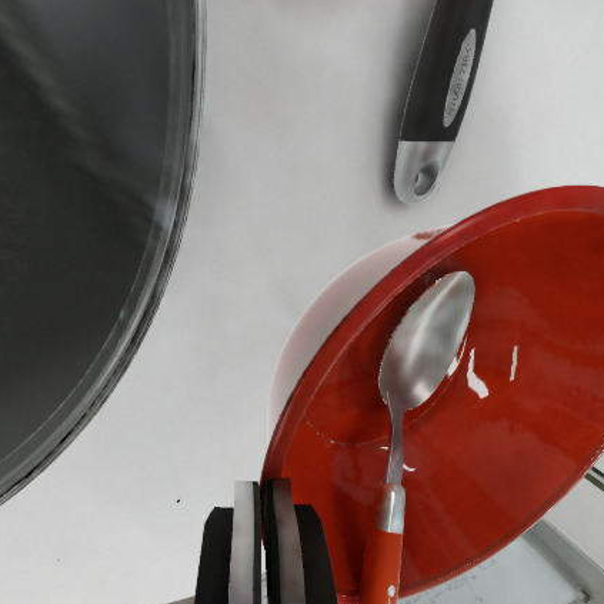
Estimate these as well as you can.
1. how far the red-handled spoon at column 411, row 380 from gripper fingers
about 100 millimeters
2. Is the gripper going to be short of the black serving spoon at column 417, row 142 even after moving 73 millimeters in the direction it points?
yes
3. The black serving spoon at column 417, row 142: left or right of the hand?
right
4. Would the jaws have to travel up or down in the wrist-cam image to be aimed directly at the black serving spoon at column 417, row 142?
up
